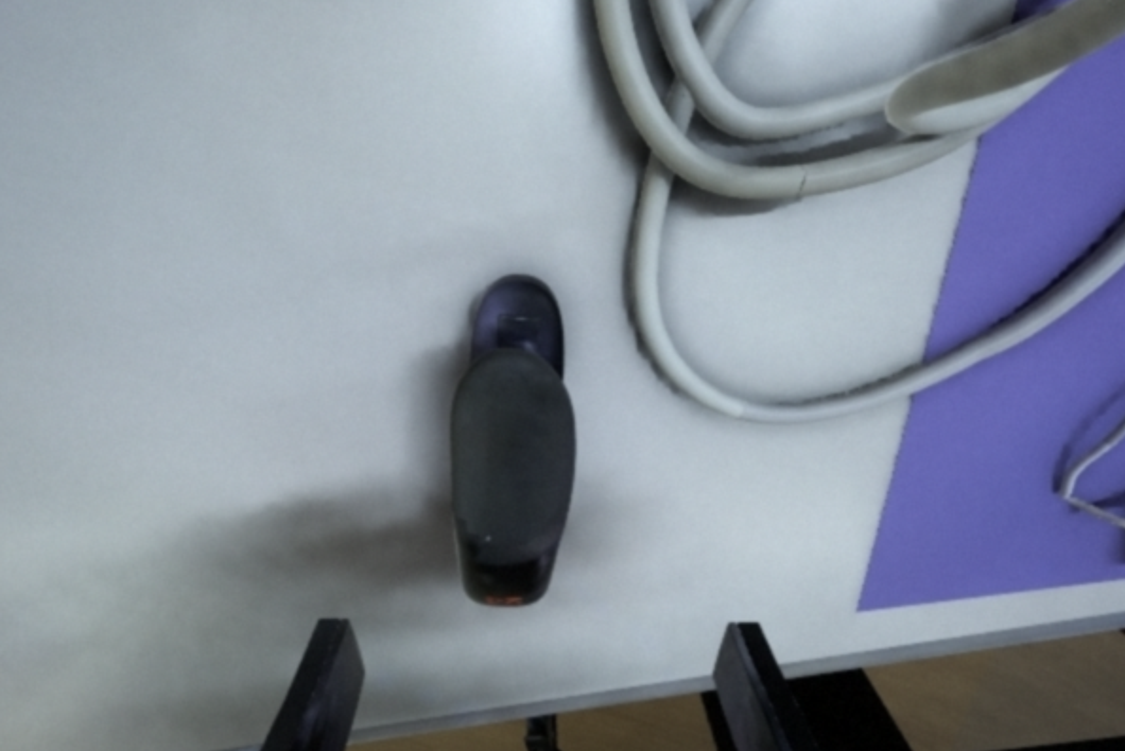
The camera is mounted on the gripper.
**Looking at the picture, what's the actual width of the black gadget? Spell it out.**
Thirty-six millimetres.

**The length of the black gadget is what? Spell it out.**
One hundred twenty millimetres.

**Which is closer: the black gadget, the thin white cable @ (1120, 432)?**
The black gadget.

